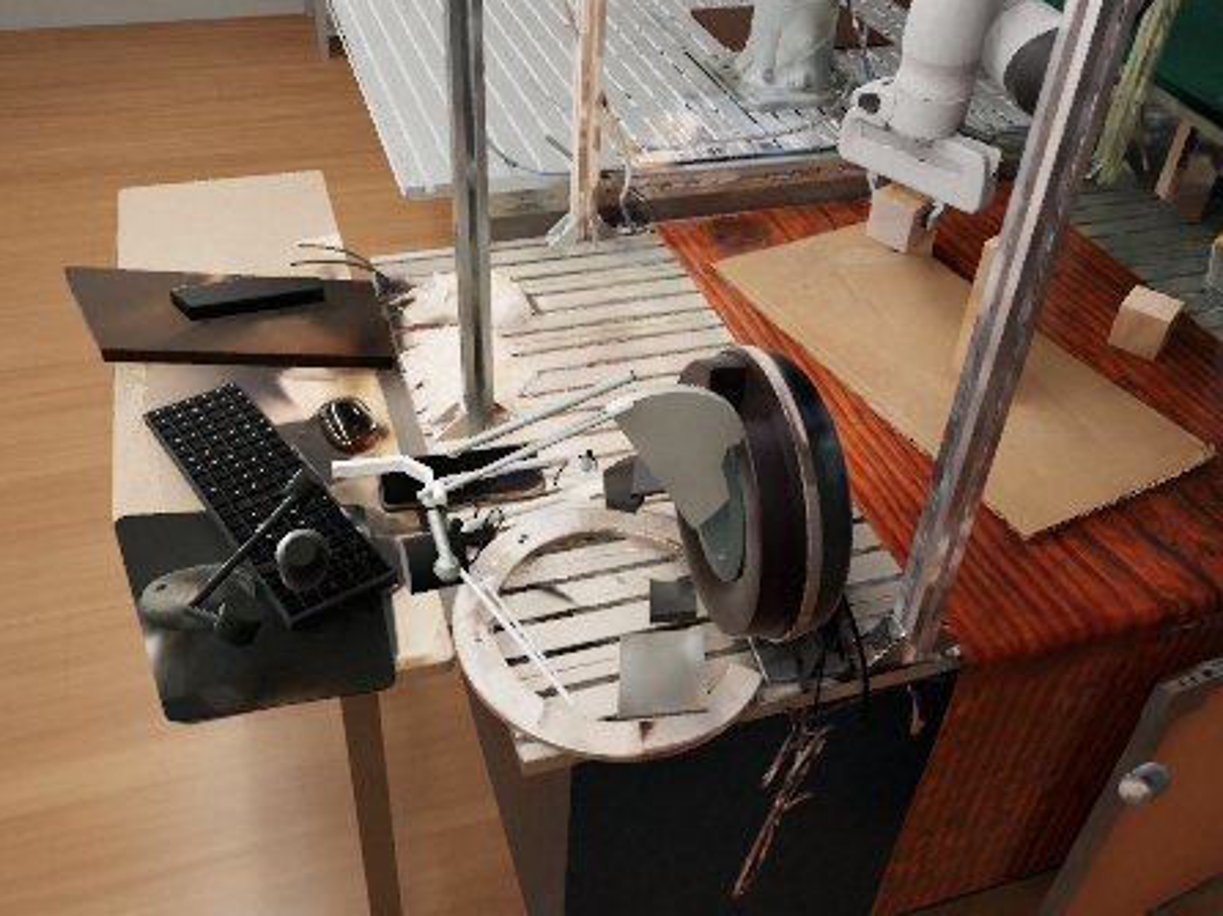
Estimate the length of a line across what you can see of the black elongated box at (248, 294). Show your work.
True span ≈ 17.7 cm
Edges: (172, 306), (323, 284)
Apparent span = √((323 − 172)² + (306 − 284)²) = 153 px
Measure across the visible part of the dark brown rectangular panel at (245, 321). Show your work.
True span ≈ 36.1 cm
Edges: (82, 313), (386, 328)
Apparent span = √((386 − 82)² + (328 − 313)²) = 304 px
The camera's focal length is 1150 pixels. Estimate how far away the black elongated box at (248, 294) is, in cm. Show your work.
Distance = focal length × true span ÷ apparent span = 1150 × 17.7 ÷ 153 = 133.0 cm
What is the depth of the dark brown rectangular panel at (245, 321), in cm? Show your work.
Distance = focal length × true span ÷ apparent span = 1150 × 36.1 ÷ 304 = 136.6 cm
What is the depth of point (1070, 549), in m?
1.144
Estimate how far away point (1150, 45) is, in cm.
167.6
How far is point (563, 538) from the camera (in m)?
1.111
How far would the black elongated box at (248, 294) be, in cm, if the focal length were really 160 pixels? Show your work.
Distance = focal length × true span ÷ apparent span = 160 × 17.7 ÷ 153 = 18.5 cm
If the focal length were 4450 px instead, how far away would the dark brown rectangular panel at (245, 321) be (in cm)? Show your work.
Distance = focal length × true span ÷ apparent span = 4450 × 36.1 ÷ 304 = 528.4 cm
